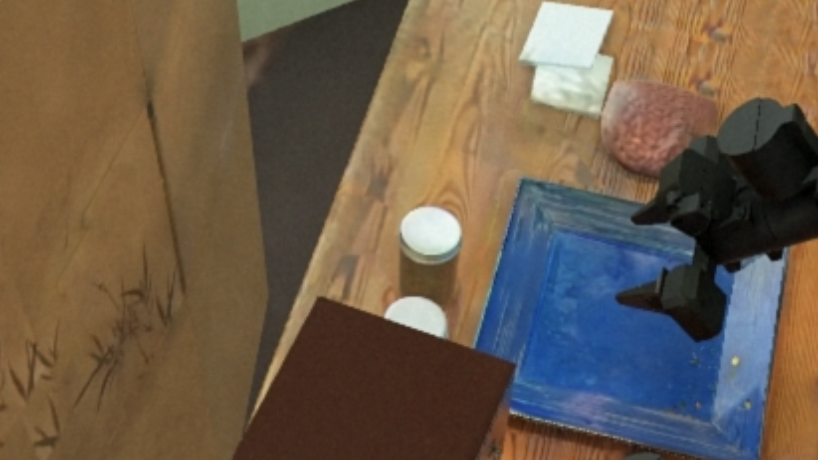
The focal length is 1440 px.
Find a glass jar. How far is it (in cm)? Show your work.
Position in the image: (442, 291)
Edges: (398, 275), (457, 279)
Span in the image = √((457 − 398)² + (279 − 275)²) = 59 px
Real span ≈ 6.3 cm
Depth = focal length × real span / span in the image = 1440 × 6.3 / 59 = 153.8 cm
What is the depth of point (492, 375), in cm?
116.3
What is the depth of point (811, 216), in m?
1.150
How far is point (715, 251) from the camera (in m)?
1.209
